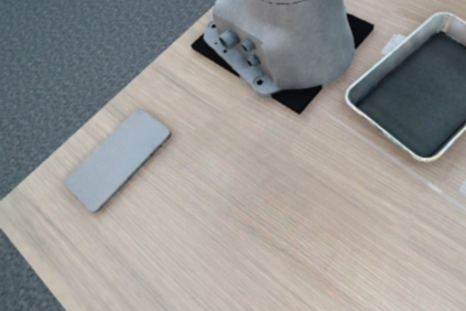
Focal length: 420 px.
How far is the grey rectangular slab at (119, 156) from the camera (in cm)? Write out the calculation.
Actual size ≈ 13.4 cm
Edge pixels: (77, 199), (156, 120)
Apparent size = √((156 - 77)² + (199 - 120)²) = 112 px
Distance = focal length · actual size / apparent size = 420 · 13.4 / 112 = 50.2 cm
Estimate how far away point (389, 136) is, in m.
0.468
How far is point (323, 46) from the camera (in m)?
0.503
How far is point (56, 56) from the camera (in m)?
1.728
